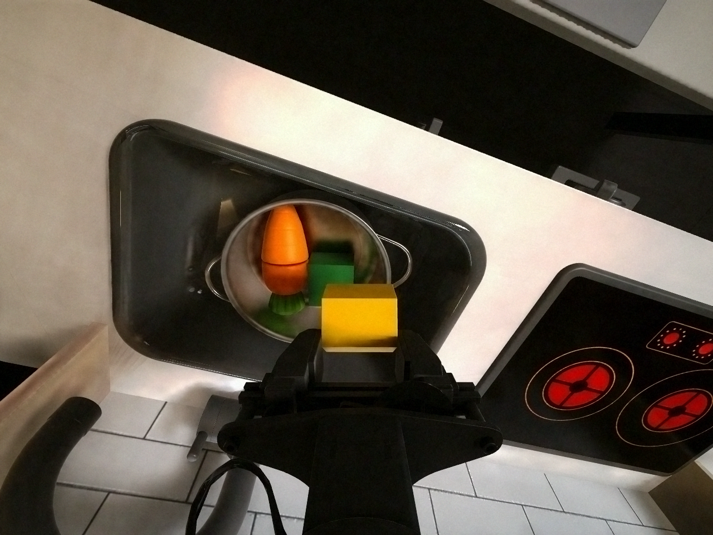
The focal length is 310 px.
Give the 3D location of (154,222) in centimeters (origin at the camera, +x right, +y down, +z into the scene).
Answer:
(-13.7, -3.0, 21.1)

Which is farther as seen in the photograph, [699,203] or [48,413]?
[699,203]

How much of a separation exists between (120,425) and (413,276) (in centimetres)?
26.6

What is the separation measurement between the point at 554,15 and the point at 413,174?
8.03 inches

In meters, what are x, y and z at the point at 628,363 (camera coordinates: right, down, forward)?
(0.227, 0.080, 0.261)

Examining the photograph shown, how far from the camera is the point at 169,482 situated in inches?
8.84

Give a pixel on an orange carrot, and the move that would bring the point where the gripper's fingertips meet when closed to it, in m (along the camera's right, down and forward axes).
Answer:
(281, 229), offset (-0.057, -0.071, 0.057)

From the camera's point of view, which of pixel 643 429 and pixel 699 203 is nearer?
pixel 643 429

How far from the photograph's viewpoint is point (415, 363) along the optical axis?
133 millimetres

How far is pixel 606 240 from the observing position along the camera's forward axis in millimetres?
211

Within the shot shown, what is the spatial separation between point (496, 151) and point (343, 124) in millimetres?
658

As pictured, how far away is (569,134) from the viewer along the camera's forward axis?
70.0cm

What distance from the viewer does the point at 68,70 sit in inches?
6.23

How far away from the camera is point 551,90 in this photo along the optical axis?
658mm

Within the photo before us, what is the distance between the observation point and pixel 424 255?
26.7 centimetres

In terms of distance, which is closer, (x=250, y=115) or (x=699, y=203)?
(x=250, y=115)

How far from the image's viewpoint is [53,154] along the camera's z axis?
6.95 inches

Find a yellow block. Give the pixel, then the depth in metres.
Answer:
[372,330], 0.162 metres

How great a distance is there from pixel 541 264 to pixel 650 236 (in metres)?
0.072
